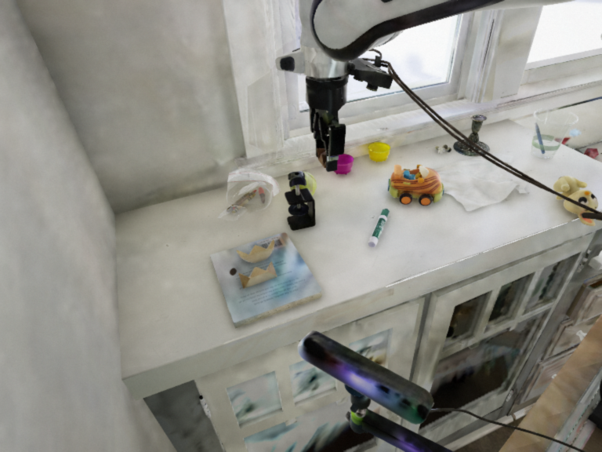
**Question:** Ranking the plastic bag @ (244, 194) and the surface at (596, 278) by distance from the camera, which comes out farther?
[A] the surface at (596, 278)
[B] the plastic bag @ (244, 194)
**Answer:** A

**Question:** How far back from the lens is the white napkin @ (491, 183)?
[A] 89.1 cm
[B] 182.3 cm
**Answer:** A

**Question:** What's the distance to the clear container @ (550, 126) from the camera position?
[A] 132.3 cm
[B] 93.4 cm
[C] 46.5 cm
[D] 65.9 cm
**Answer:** B

